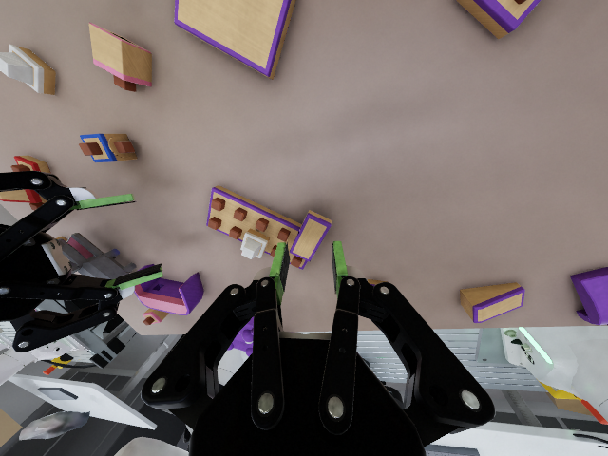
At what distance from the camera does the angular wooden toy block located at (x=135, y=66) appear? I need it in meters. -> About 0.179 m from the camera.
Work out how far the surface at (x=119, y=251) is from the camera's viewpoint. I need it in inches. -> 13.8 in.
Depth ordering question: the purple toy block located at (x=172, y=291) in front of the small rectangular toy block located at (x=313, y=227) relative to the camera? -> no
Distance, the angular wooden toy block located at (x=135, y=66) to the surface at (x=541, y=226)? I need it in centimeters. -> Approximately 46.8 cm.
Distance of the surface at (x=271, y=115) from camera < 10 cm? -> no
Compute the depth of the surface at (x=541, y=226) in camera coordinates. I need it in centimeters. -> Approximately 19.8 cm.
